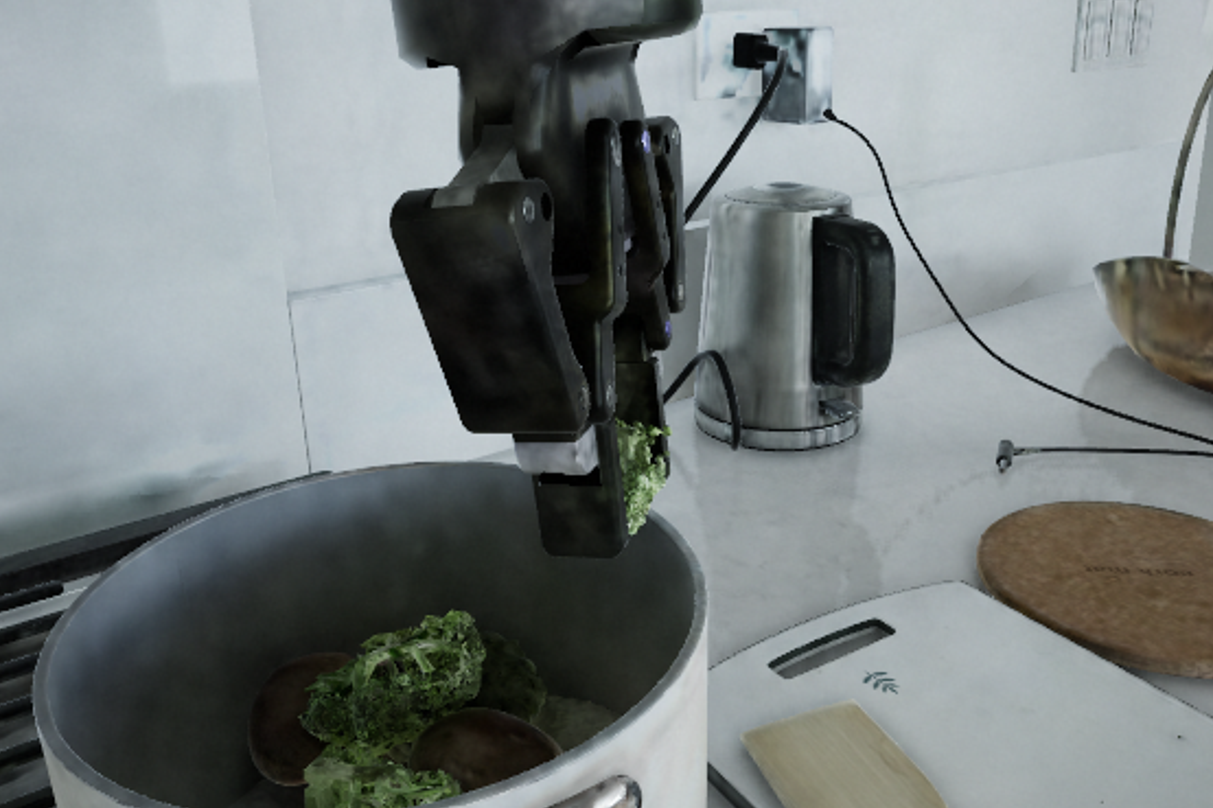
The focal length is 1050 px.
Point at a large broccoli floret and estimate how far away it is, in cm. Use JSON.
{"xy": [393, 714], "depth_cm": 35.0}
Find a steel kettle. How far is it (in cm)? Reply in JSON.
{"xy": [802, 336], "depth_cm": 78.8}
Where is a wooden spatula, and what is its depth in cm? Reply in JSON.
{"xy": [839, 749], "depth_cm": 46.1}
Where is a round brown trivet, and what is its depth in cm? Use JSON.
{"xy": [1025, 559], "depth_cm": 62.5}
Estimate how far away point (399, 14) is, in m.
0.239
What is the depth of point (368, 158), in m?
0.741
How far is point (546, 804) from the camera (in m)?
0.250
